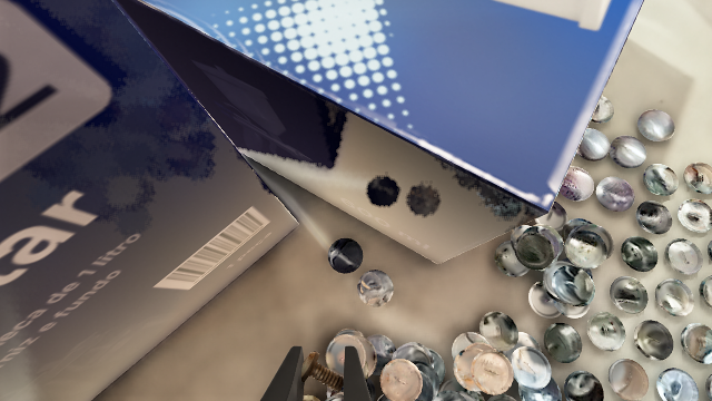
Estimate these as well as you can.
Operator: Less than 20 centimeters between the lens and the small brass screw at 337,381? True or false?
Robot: true
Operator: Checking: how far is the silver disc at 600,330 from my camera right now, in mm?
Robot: ~195 millimeters
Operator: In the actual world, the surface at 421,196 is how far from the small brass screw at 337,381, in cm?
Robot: ~6.5 centimeters
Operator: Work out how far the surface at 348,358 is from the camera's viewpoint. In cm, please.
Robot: ~10.4 centimeters
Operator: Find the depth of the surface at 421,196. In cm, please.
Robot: ~12.0 centimeters
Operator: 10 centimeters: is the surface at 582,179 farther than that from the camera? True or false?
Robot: true
